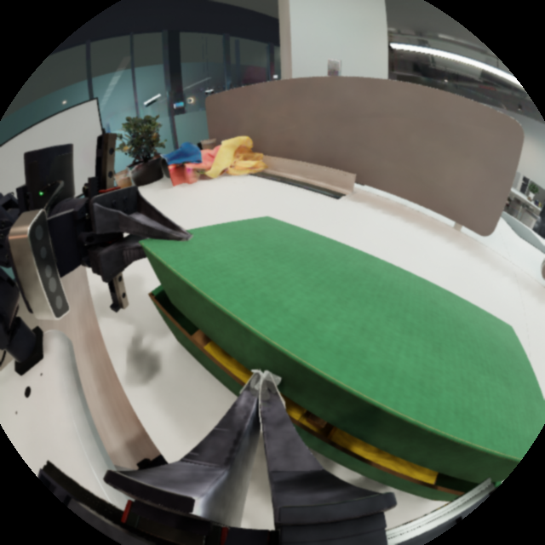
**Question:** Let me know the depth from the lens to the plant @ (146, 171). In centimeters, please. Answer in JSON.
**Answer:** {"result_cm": 67.3}

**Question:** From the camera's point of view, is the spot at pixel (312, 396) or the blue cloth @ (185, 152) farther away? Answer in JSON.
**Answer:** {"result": "blue cloth @ (185, 152)"}

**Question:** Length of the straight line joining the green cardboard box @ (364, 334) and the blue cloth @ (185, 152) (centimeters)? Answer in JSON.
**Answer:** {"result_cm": 78.0}

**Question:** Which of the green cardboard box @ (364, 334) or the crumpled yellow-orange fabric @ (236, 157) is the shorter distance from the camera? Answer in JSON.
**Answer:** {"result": "green cardboard box"}

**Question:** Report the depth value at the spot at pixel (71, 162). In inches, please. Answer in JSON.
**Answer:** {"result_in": 5.1}

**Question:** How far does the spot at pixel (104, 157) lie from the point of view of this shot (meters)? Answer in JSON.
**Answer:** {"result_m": 0.118}

